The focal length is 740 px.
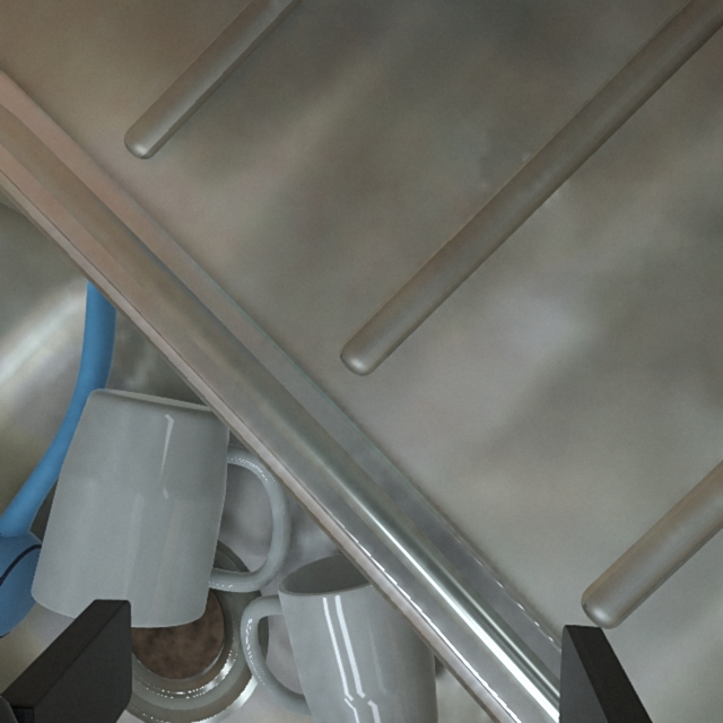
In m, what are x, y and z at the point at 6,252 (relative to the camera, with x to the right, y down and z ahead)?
(-0.174, -0.053, 0.364)

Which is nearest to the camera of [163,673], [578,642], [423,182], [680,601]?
[578,642]

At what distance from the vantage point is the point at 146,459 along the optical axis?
1.106ft

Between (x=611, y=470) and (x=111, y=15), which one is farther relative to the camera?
(x=111, y=15)

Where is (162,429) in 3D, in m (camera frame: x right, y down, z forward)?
(-0.091, 0.031, 0.341)

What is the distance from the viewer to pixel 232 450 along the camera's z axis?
37.1 centimetres

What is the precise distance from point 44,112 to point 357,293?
0.125m

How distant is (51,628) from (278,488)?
0.532 ft

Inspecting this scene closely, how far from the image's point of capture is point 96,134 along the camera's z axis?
0.247 meters

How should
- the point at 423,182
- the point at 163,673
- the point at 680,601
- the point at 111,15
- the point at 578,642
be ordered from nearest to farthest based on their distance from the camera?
the point at 578,642 < the point at 680,601 < the point at 423,182 < the point at 111,15 < the point at 163,673

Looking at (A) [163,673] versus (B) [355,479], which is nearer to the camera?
(B) [355,479]

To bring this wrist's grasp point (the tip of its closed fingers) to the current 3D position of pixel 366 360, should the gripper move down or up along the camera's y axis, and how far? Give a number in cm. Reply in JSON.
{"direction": "up", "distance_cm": 5.7}

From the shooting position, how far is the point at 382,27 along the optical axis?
23.3 centimetres

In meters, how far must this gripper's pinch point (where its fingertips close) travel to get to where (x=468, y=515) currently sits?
0.068

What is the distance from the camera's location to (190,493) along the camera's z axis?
34.5 cm

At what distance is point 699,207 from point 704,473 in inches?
2.96

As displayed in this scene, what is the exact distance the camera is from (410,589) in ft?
0.699

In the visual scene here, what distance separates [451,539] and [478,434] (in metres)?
0.031

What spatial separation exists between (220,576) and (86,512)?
75 mm

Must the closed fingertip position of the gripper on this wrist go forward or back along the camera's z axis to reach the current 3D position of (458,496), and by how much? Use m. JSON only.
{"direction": "forward", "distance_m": 0.059}

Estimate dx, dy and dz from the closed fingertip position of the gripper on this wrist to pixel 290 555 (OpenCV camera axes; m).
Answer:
(-0.034, 0.046, 0.236)

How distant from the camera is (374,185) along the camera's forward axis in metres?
0.229

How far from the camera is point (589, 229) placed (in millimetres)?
216

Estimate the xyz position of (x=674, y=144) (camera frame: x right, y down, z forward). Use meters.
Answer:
(0.090, -0.063, 0.214)

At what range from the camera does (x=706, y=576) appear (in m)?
0.203

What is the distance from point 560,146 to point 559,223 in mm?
22
